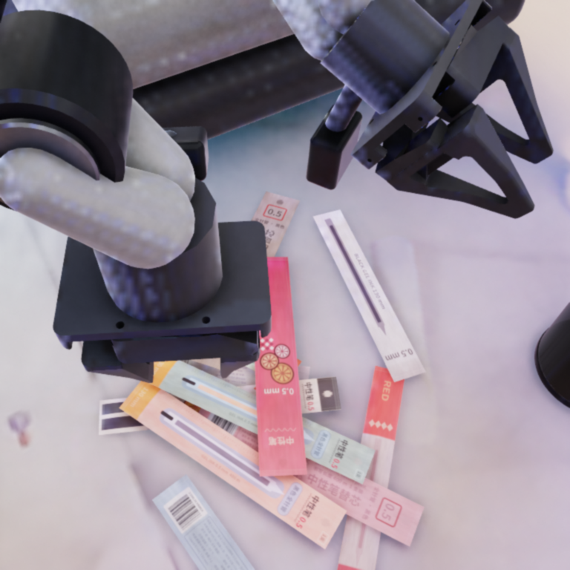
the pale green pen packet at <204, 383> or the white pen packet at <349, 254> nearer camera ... the pale green pen packet
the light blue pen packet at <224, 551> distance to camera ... 403 mm
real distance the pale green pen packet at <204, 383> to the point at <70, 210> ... 268 mm
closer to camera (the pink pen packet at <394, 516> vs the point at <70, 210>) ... the point at <70, 210>
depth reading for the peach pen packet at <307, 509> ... 413 mm
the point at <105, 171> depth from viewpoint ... 214 mm
